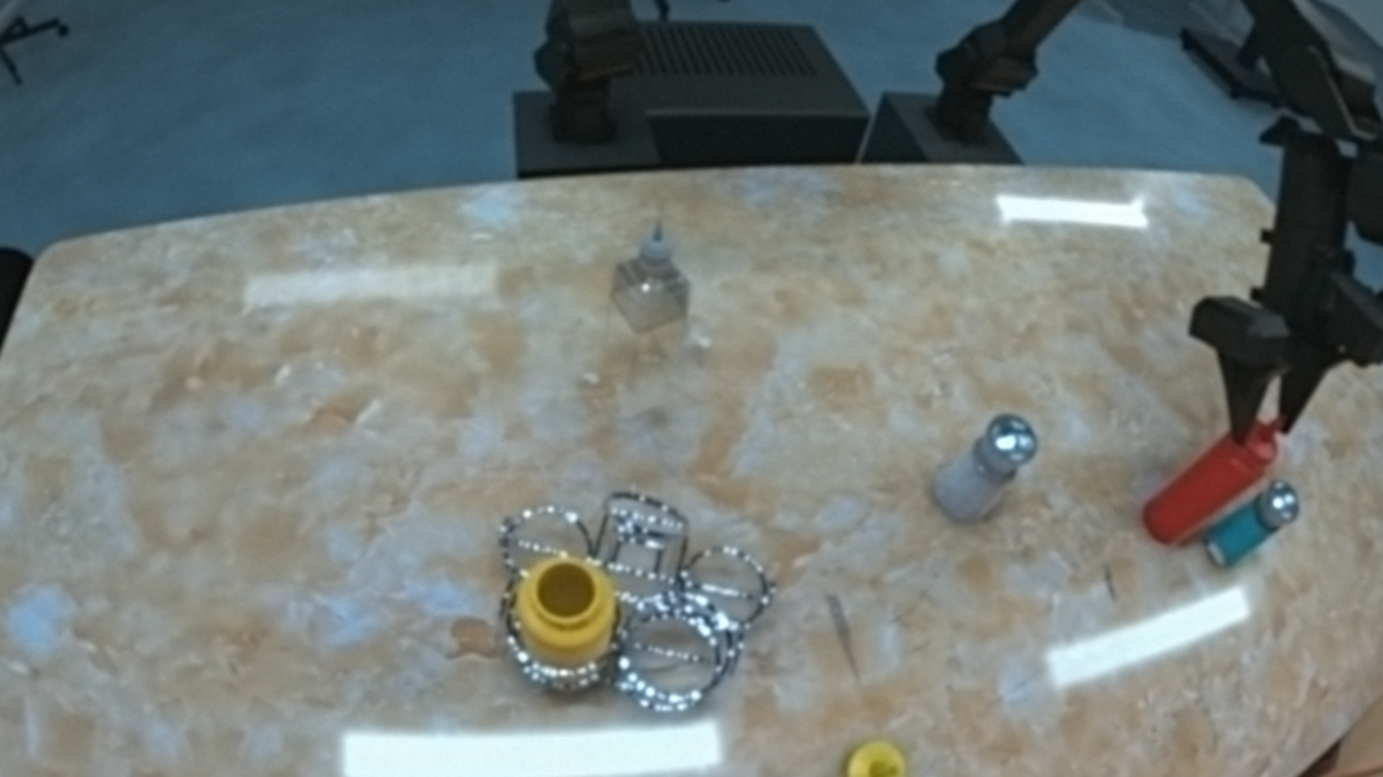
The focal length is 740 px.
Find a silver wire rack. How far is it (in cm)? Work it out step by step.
Location: (753, 621)
Edges: (504, 569), (754, 626)
Span in the image = √((754 - 504)² + (626 - 569)²) = 256 px
Physical span ≈ 15.0 cm
Distance from the camera = focal length × physical span / span in the image = 740 × 15.0 / 256 = 43.4 cm
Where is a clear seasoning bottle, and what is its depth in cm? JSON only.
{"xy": [642, 299], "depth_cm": 46.8}
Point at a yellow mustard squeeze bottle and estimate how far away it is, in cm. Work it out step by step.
Location: (553, 638)
Edges: (518, 613), (613, 613)
Span in the image = 613 - 518 = 95 px
Physical span ≈ 4.4 cm
Distance from the camera = focal length × physical span / span in the image = 740 × 4.4 / 95 = 34.3 cm
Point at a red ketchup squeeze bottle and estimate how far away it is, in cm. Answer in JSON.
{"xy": [1193, 487], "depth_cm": 43.5}
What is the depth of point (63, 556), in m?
0.41
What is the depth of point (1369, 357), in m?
0.28
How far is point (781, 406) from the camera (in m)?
0.54
